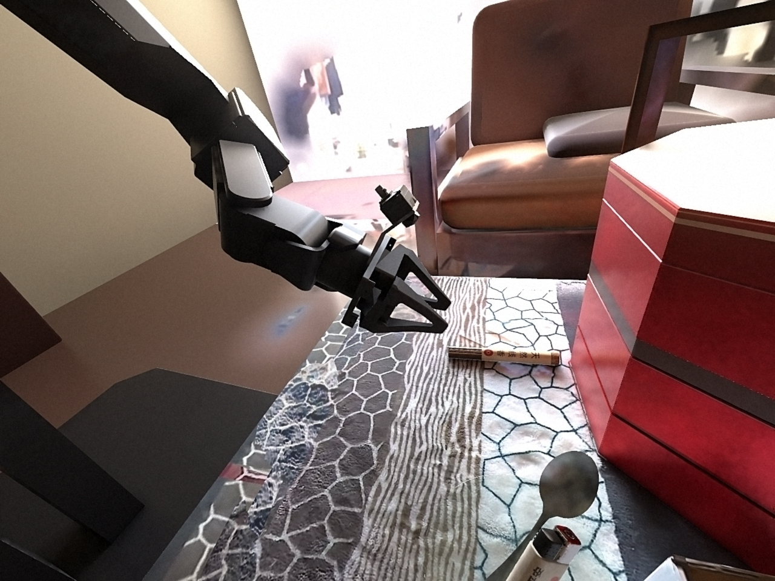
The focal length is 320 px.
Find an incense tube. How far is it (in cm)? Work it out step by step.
Position in the image: (473, 353)
Opposite edges: (446, 351), (555, 358)
Span in pixels = √((555 − 446)² + (358 − 351)²) = 109 px
Real span ≈ 11.7 cm
Depth = focal length × real span ÷ span in pixels = 320 × 11.7 ÷ 109 = 34.3 cm
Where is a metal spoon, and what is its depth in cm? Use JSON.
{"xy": [561, 497], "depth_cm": 18.6}
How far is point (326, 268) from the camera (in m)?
0.326
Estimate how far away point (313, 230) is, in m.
0.333
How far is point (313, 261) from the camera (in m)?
0.316
